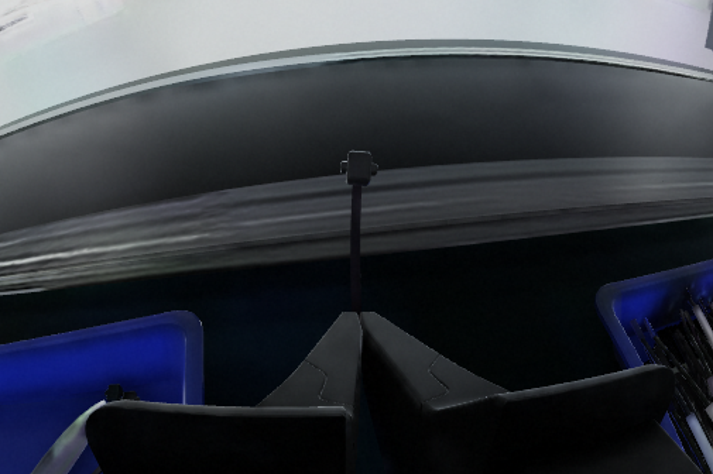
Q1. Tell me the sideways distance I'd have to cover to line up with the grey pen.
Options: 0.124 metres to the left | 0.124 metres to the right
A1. 0.124 metres to the left

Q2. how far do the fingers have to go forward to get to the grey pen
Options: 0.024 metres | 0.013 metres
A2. 0.013 metres

